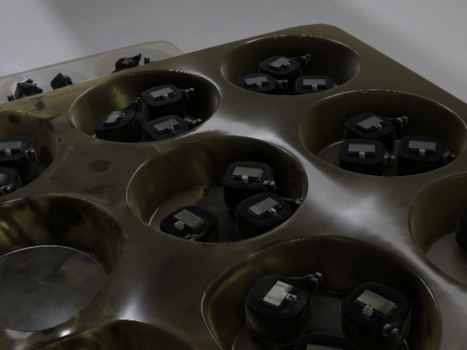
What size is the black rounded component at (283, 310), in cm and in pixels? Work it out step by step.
Actual span ≈ 3.4 cm
Edges: (282, 276), (286, 345)
Span in the image = √((286 - 282)² + (345 - 276)²) = 69 px
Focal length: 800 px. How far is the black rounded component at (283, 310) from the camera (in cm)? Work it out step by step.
Distance from the camera = focal length × actual span / span in the image = 800 × 3.4 / 69 = 39.4 cm
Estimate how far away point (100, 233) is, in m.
0.457
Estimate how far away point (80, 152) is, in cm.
50.5
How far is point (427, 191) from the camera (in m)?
0.440
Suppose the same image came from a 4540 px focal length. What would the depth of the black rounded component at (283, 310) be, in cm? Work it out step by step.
Distance from the camera = focal length × actual span / span in the image = 4540 × 3.4 / 69 = 223.7 cm
